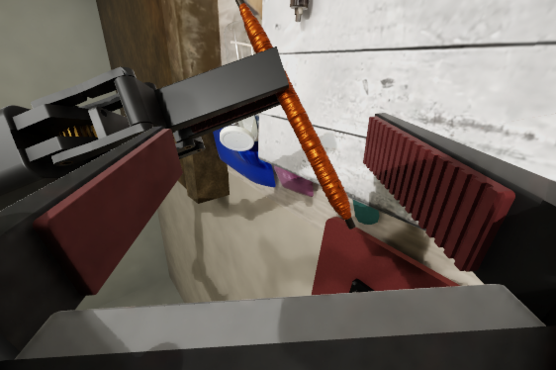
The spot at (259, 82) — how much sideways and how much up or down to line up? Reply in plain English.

Before approaching the spot at (259, 82), the arm must first move 1 centimeter to the left and 2 centimeters up.

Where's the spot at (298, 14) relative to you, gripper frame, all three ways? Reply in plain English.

I can touch the spot at (298, 14) with my fingertips by moving 4 centimeters to the right, 8 centimeters up and 26 centimeters forward.

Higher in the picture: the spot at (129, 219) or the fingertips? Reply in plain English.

The fingertips are higher in the picture.

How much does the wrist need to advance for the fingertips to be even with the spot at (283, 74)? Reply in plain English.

The gripper's remaining advance to be level with the spot at (283, 74) is 4 centimeters.

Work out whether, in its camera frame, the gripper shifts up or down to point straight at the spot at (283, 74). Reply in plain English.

Seen from the hand camera, aiming at the spot at (283, 74) calls for a shift up.

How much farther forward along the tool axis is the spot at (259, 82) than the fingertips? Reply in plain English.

Along the gripper's pointing direction, the spot at (259, 82) lies ahead of the fingertips by 3 centimeters.

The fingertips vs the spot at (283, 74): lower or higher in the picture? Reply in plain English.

In the picture, the fingertips appear lower than the spot at (283, 74).

